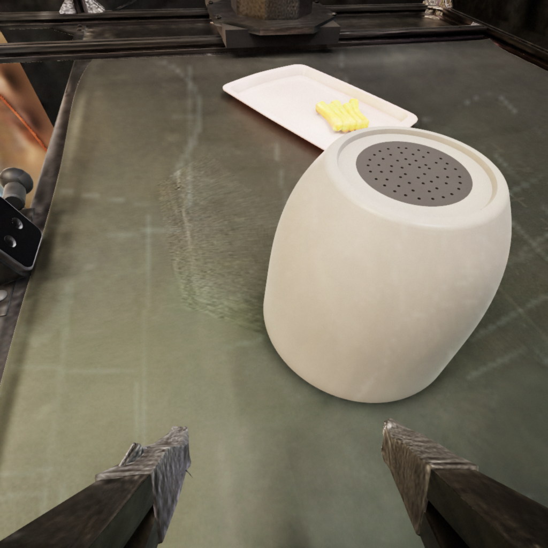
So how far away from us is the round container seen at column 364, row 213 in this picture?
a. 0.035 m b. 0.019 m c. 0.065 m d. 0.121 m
d.
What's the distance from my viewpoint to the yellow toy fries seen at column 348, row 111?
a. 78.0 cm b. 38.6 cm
b.
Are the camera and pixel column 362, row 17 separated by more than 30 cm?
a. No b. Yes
b.
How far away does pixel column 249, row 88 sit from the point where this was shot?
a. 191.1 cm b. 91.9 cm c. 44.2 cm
c.
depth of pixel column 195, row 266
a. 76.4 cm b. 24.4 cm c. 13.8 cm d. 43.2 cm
b.
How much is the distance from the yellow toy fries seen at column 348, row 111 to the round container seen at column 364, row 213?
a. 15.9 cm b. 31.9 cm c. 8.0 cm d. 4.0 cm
b.
